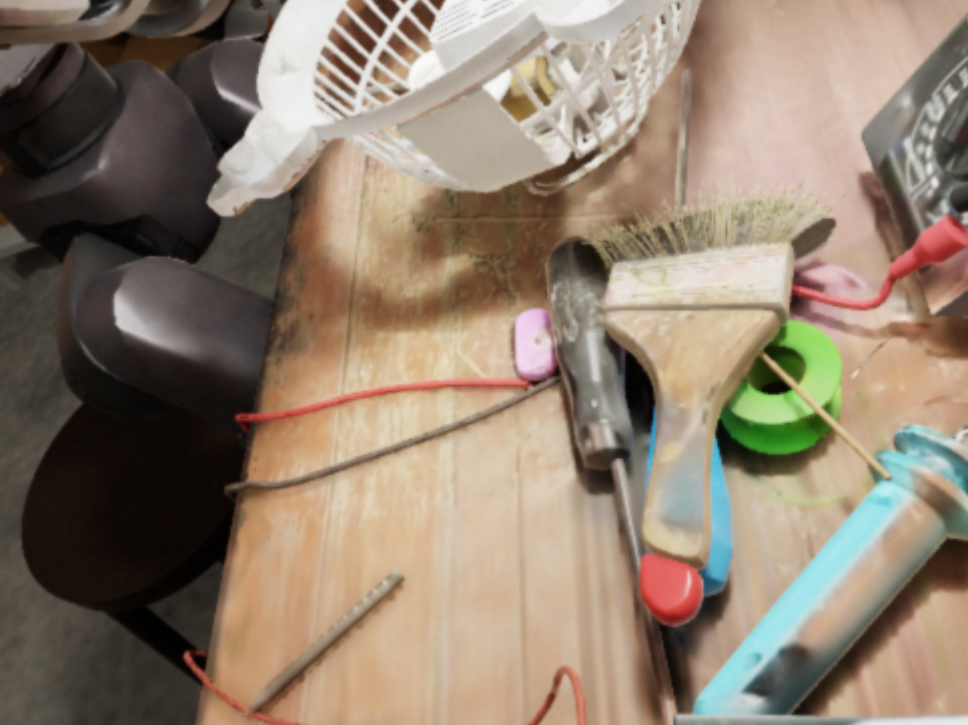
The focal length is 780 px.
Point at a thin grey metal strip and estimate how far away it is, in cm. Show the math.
Position in the image: (387, 583)
Edge pixels: (240, 718), (402, 572)
Size in the image = √((402 − 240)² + (718 − 572)²) = 218 px
True size ≈ 8.6 cm
Depth = focal length × true size ÷ size in the image = 780 × 8.6 ÷ 218 = 30.8 cm
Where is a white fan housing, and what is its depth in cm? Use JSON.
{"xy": [461, 111], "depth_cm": 31.6}
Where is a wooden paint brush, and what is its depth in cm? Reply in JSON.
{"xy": [718, 303], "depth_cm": 29.2}
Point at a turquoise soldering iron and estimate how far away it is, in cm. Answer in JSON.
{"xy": [926, 471], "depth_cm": 23.5}
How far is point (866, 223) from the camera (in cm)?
33.4
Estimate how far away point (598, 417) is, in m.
0.30
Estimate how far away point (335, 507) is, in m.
0.35
